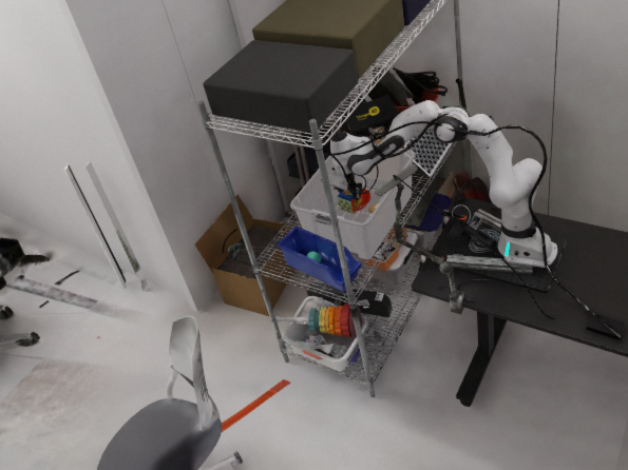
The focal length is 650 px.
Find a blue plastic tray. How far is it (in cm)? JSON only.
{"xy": [292, 247], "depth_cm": 297.6}
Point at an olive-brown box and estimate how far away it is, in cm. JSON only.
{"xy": [362, 8], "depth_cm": 258.9}
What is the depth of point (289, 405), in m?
3.217
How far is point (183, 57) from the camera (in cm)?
328.4
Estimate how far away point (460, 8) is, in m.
3.250
